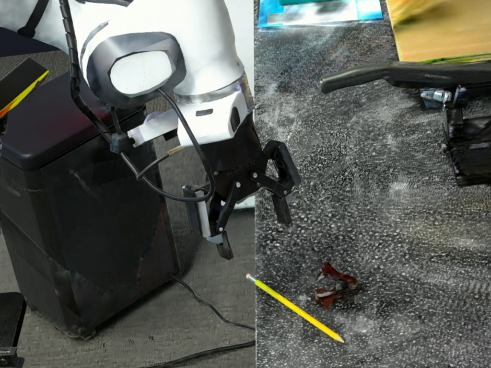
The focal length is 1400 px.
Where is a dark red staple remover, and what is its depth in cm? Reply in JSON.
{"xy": [345, 283], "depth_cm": 175.2}
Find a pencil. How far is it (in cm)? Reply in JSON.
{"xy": [256, 282], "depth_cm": 179.8}
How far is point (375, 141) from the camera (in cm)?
204.1
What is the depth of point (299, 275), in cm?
180.9
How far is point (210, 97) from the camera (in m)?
1.591
